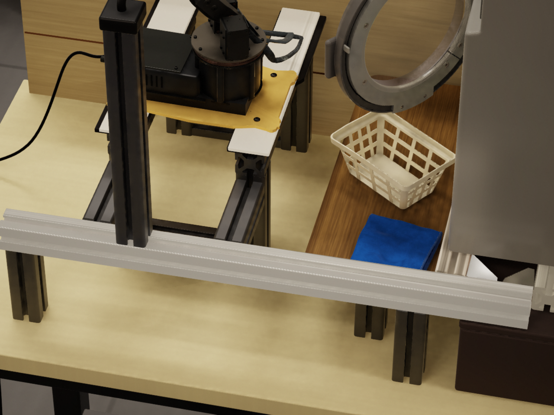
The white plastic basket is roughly 0.10 m across.
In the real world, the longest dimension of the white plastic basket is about 0.15 m.
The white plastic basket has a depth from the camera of 2.64 m.
